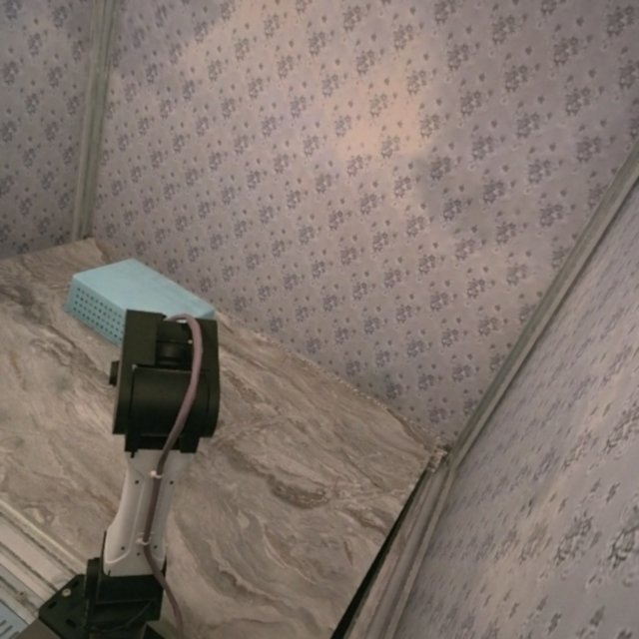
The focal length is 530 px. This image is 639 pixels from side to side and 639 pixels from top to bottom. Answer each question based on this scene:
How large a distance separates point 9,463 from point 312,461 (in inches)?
20.45

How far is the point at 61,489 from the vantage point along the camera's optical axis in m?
0.81

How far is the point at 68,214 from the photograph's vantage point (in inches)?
58.76

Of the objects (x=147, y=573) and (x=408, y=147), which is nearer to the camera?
(x=147, y=573)

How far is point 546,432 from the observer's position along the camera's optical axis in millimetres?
599

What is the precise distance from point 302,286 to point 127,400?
87.1cm

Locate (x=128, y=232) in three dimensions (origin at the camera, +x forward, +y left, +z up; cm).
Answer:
(149.7, 54.3, 24.8)

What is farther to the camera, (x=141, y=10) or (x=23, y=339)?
(x=141, y=10)

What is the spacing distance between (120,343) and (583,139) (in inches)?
39.63

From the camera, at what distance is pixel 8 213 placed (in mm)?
1321

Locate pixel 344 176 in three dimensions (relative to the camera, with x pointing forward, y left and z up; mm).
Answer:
(1169, -56, 318)

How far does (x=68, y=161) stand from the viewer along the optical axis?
1.40 metres

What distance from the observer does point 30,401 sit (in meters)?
0.94

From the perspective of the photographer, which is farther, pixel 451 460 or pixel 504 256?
pixel 451 460

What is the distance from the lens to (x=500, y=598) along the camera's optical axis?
1.444 feet

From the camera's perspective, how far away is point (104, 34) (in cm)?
129.0

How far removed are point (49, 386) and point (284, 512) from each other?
49.6cm
